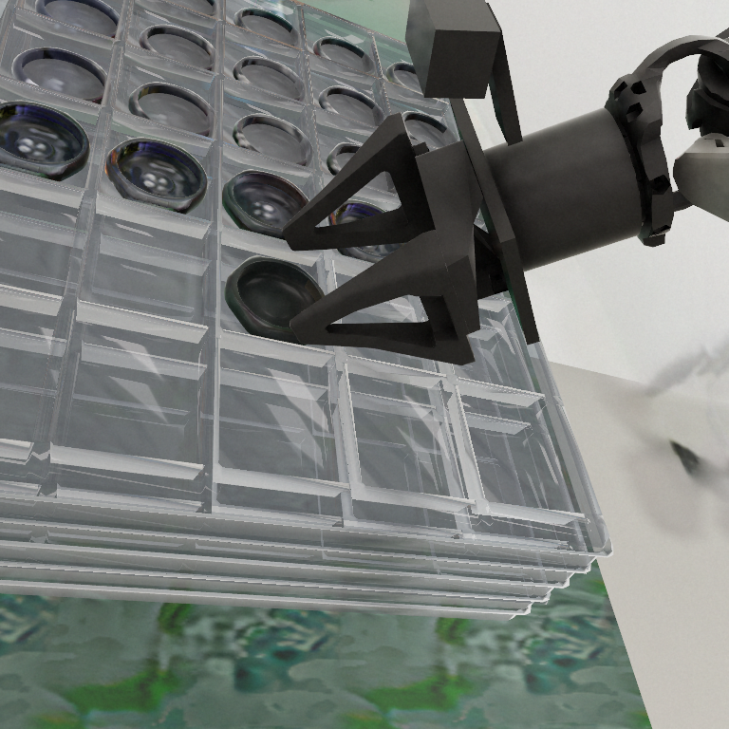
- Please report the distance between the lens and the spot at pixel <279, 188>. Answer in m. Number only.
= 0.413
- I want the one farther from the camera, the spot at pixel <263, 330> or the spot at pixel <388, 71>.
= spot at pixel <388, 71>
- Can you tell if the spot at pixel <466, 266> is closer to the camera than the spot at pixel <401, 214>?
= Yes
- From where the camera sits, does the spot at pixel <270, 209> lie nearer than the spot at pixel <456, 322>?
= No
- how far apart the spot at pixel <270, 209> and the spot at pixel <279, 188>
Answer in m. Number only.
= 0.018
